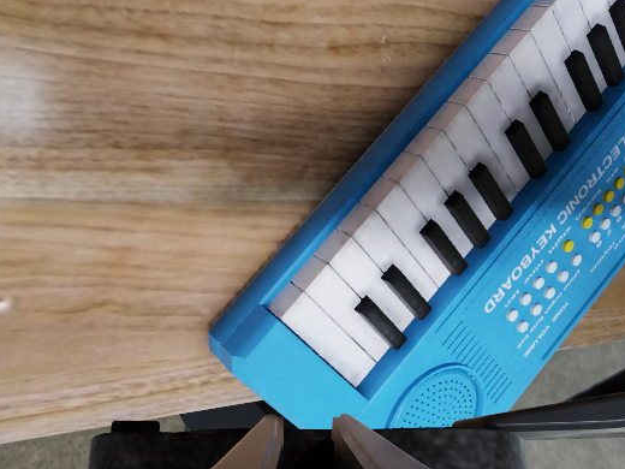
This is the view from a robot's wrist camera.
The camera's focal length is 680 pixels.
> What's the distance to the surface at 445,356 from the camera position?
34.7 cm
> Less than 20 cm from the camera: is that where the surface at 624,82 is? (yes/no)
No
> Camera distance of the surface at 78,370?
29.1 cm
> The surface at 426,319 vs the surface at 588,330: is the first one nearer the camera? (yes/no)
Yes
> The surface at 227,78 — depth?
28.5 cm
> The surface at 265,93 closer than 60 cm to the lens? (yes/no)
Yes
